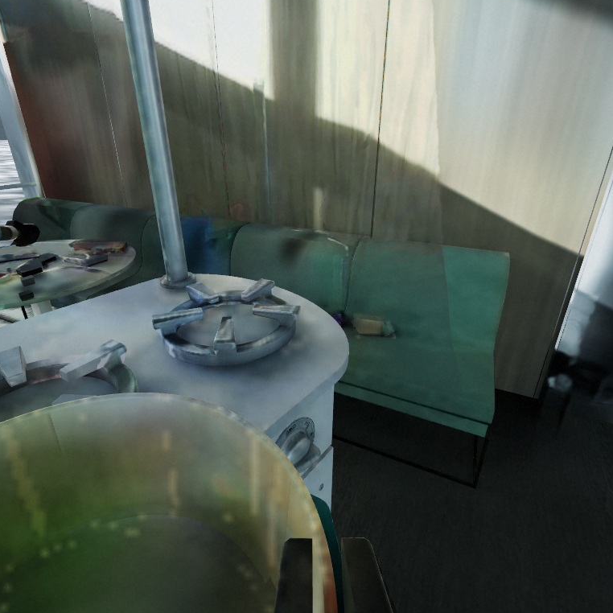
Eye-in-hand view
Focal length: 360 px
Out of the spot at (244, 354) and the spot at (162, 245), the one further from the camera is the spot at (162, 245).
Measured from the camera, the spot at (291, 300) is 42 cm away.
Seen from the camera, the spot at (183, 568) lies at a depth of 13 cm.
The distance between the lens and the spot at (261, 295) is 39 cm.
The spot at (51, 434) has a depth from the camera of 12 cm.
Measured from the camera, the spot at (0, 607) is 12 cm away.
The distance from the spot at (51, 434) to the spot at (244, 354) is 18 cm.
